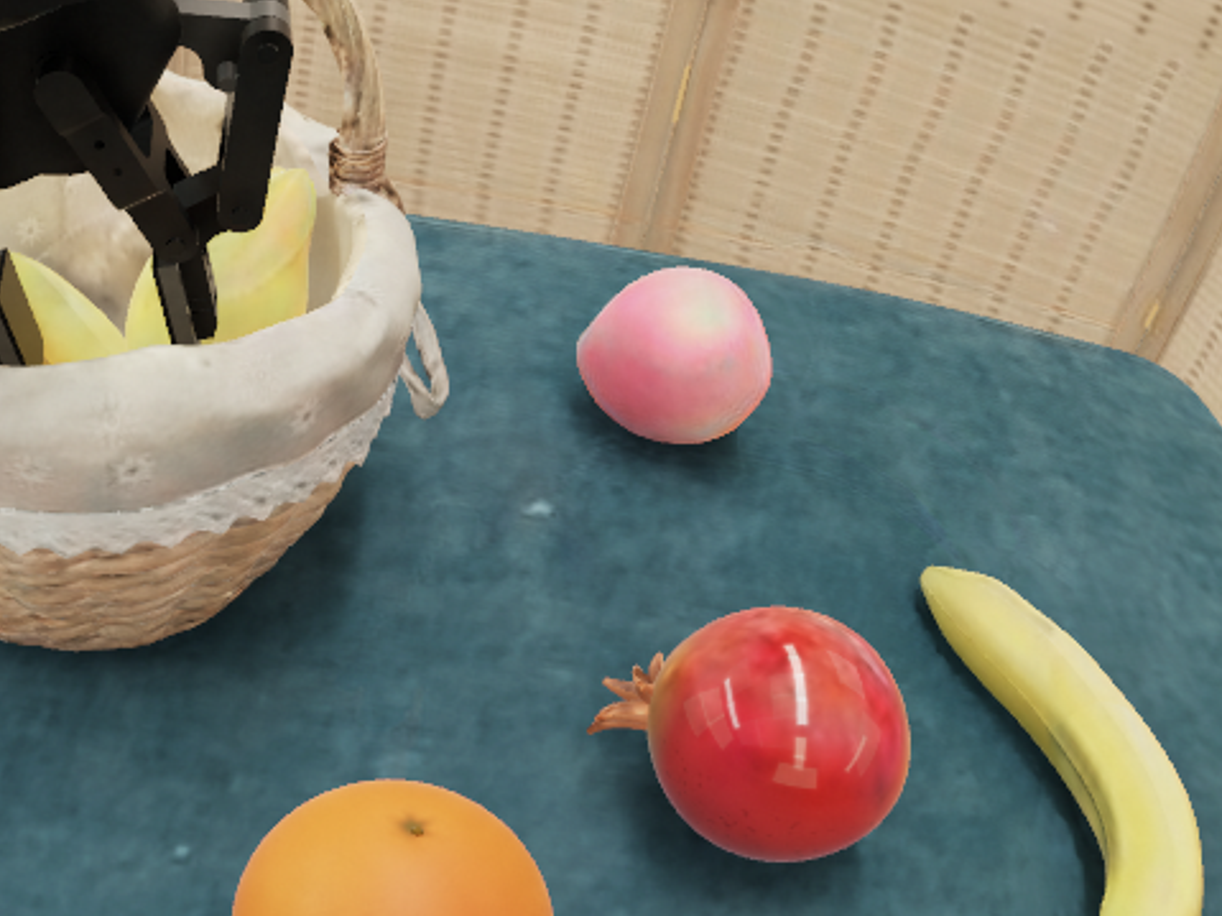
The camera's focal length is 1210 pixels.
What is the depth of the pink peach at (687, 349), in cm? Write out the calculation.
Real span ~ 7.5 cm
Endpoints: (617, 420), (744, 293)
Apparent span = sqrt((744 - 617)**2 + (420 - 293)**2) = 180 px
Distance from the camera = focal length * real span / apparent span = 1210 * 7.5 / 180 = 50.4 cm
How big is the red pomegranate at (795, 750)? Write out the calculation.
Real span ~ 7.7 cm
Endpoints: (681, 645), (877, 826)
Apparent span = sqrt((877 - 681)**2 + (826 - 645)**2) = 267 px
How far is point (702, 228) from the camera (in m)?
1.131
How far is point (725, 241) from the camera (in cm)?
113.5
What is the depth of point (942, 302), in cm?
112.4
